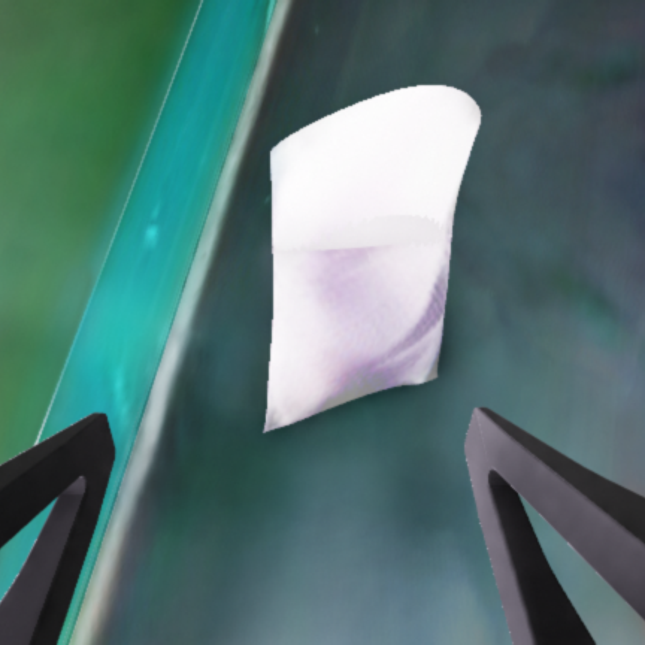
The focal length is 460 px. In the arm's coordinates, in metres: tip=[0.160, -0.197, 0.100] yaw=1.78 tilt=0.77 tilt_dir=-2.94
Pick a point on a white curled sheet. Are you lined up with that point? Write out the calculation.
White curled sheet: at (348, 244)
Spot straight below the gripper: (294, 432)
Error right in the picture ≈ 0.023 m
Error up in the picture ≈ 0.086 m
Picture right, in the arm's axes = (cos(yaw), sin(yaw)) = (cos(1.78), sin(1.78)) = (-0.208, 0.978)
Picture up, in the arm's axes = (-sin(yaw), cos(yaw)) = (-0.978, -0.208)
Move = error right × picture right + error up × picture up = 0.023 × (-0.208, 0.978) + 0.086 × (-0.978, -0.208) = (-0.089, 0.005) m
Target = tip + move = (0.160, -0.197) + (-0.089, 0.005) = (0.071, -0.192) m
Length of the move = √((-0.089)² + 0.005²) = 0.089 m
Lined up (within 0.02 m)? 0.089 ≥ 0.02, so no
